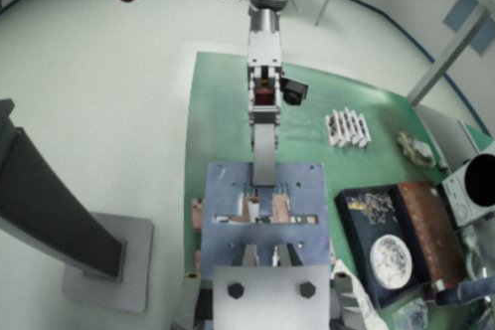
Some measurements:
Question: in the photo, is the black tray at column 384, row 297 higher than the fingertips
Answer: no

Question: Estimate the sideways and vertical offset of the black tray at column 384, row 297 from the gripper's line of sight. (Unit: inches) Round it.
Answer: 8 inches right; 6 inches down

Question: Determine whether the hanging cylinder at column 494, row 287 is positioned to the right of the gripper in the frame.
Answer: yes

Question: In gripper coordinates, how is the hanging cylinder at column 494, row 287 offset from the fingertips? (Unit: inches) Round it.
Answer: 14 inches right; 4 inches down; 1 inch forward

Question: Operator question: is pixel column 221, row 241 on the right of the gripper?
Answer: no

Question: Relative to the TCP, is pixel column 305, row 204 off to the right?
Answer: yes

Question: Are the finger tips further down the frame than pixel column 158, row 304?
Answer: no

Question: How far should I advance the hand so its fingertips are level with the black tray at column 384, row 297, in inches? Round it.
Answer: 6 inches

